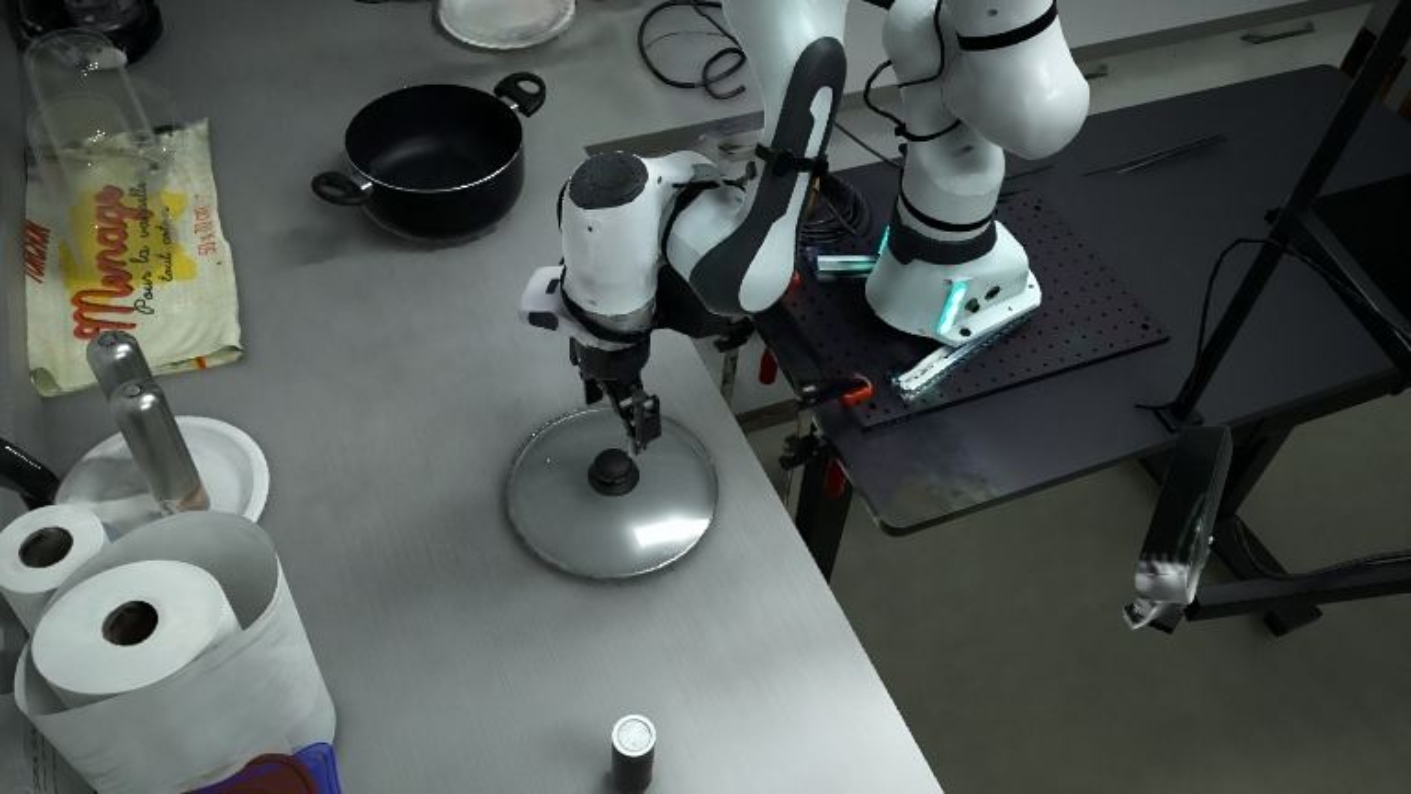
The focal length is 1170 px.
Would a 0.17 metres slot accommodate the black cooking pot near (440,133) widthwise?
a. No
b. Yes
a.
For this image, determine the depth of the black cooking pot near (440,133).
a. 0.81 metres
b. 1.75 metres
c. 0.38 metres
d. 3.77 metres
b.
